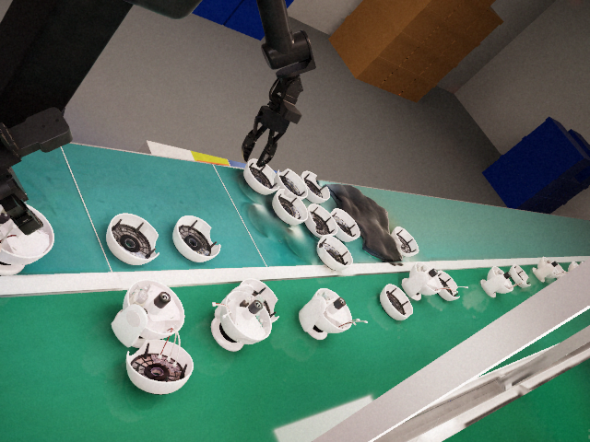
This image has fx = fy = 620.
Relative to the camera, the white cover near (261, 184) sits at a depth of 1.76 m.
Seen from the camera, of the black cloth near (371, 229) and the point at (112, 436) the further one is the black cloth near (371, 229).
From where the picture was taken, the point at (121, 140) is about 2.80 m away.
